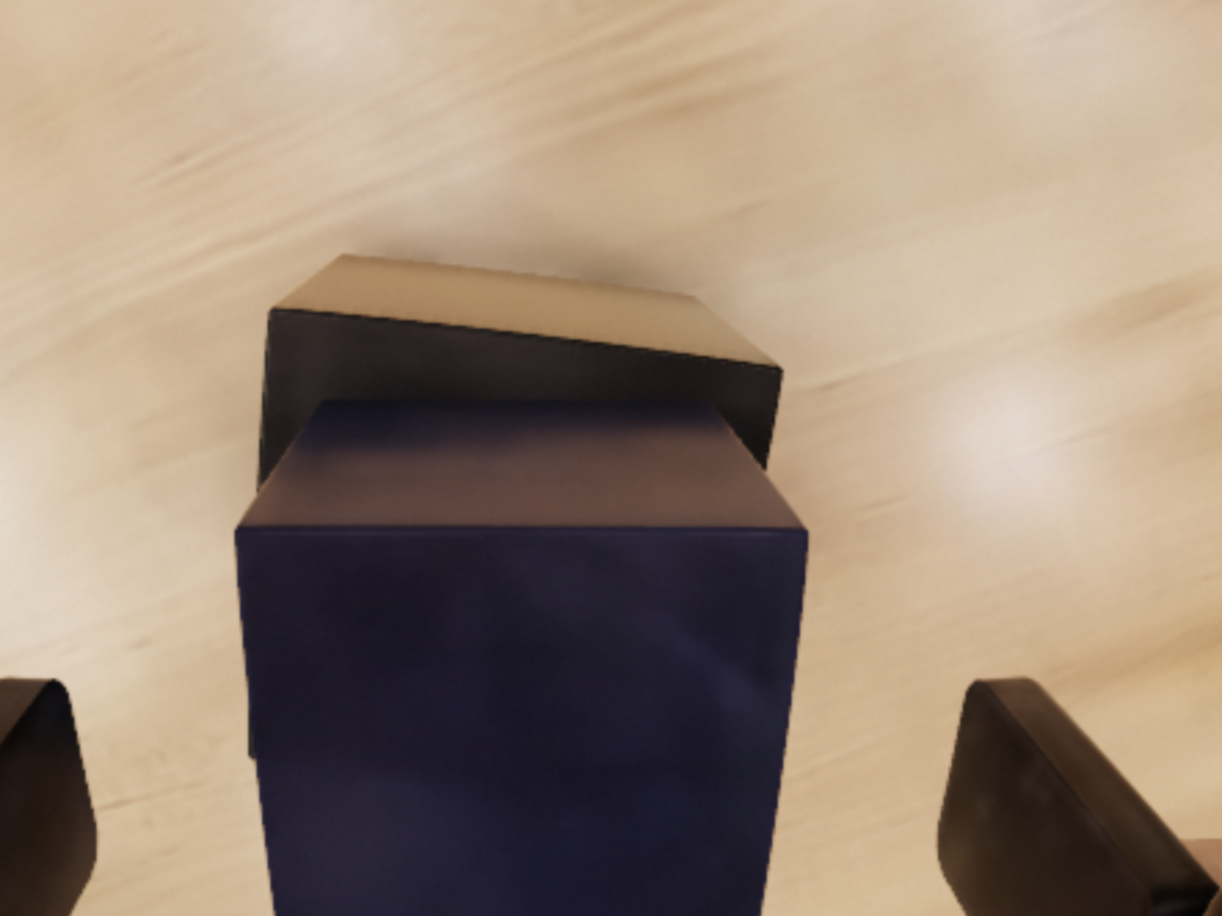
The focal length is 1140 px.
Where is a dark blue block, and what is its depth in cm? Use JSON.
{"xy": [459, 646], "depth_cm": 9.8}
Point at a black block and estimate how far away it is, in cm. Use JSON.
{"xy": [324, 318], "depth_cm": 13.8}
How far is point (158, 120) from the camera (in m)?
0.19
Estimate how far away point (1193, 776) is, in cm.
24.2
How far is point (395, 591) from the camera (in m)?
0.10
